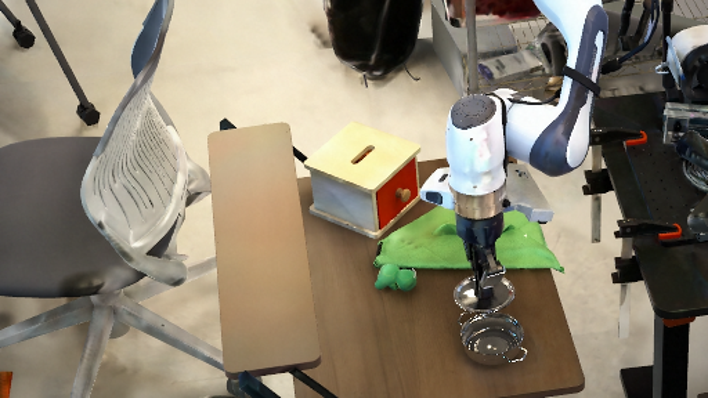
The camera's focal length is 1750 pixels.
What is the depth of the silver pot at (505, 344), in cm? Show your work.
Real size ≈ 9.9 cm
Edge pixels: (460, 338), (522, 338)
Size in the image = 522 − 460 = 62 px
Distance from the camera = focal length × real size ÷ size in the image = 1750 × 9.9 ÷ 62 = 279.4 cm
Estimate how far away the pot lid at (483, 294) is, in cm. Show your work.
Real size ≈ 9.9 cm
Edge pixels: (453, 292), (514, 297)
Size in the image = √((514 − 453)² + (297 − 292)²) = 61 px
Distance from the camera = focal length × real size ÷ size in the image = 1750 × 9.9 ÷ 61 = 284.0 cm
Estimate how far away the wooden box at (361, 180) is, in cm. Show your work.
Real size ≈ 18.3 cm
Edge pixels: (344, 227), (381, 131)
Size in the image = √((381 − 344)² + (227 − 131)²) = 103 px
Distance from the camera = focal length × real size ÷ size in the image = 1750 × 18.3 ÷ 103 = 310.9 cm
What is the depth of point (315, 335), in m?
2.65
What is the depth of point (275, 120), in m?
4.56
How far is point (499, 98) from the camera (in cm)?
261.8
